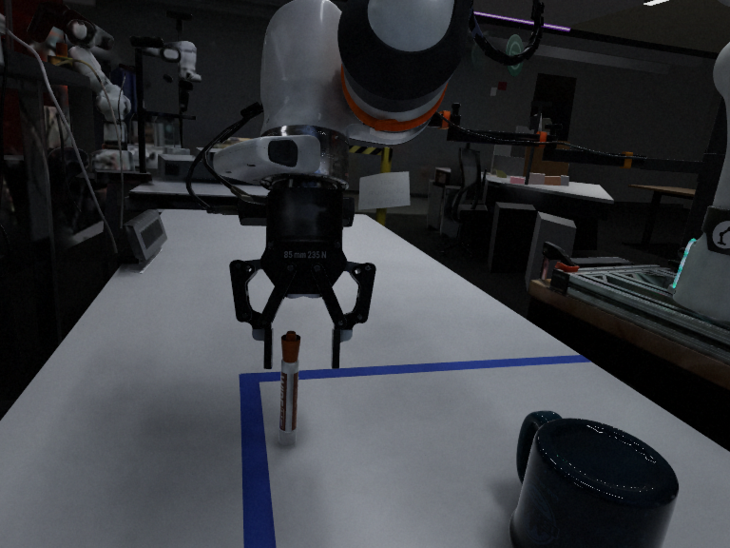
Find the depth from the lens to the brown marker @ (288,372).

438 millimetres.

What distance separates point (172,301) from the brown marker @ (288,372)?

462 millimetres.

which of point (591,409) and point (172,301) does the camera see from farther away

Point (172,301).

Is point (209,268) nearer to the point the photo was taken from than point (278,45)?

No.

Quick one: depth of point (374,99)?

376 millimetres.

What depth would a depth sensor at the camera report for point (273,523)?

370 millimetres.

